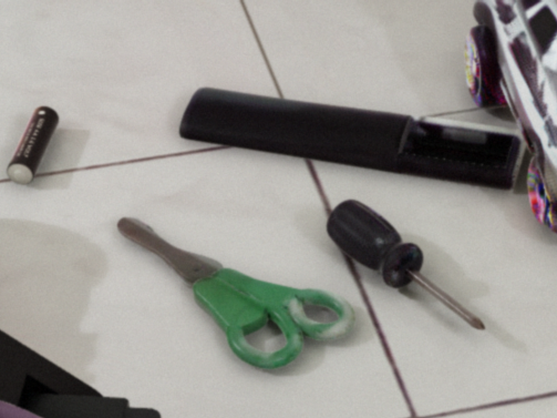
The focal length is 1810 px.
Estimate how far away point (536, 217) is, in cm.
86.2
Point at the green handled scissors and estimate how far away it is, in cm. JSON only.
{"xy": [249, 301], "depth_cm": 81.8}
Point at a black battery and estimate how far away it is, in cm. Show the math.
Pixel: (34, 140)
Edges: (20, 139), (46, 151)
Apparent size = sqrt((46 - 20)**2 + (151 - 139)**2) = 29 px
Real size ~ 1.4 cm
Distance from the camera = focal length * real size / apparent size = 1810 * 1.4 / 29 = 87.4 cm
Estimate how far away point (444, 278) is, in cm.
83.8
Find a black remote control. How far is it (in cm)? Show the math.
Pixel: (414, 156)
Edges: (185, 109), (521, 161)
Apparent size = sqrt((521 - 185)**2 + (161 - 109)**2) = 340 px
Real size ~ 17.1 cm
Distance from the camera = focal length * real size / apparent size = 1810 * 17.1 / 340 = 91.0 cm
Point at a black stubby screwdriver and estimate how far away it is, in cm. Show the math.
Pixel: (349, 220)
Edges: (394, 288), (422, 251)
Apparent size = sqrt((422 - 394)**2 + (288 - 251)**2) = 46 px
Real size ~ 2.1 cm
Distance from the camera = focal length * real size / apparent size = 1810 * 2.1 / 46 = 82.6 cm
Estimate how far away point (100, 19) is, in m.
1.01
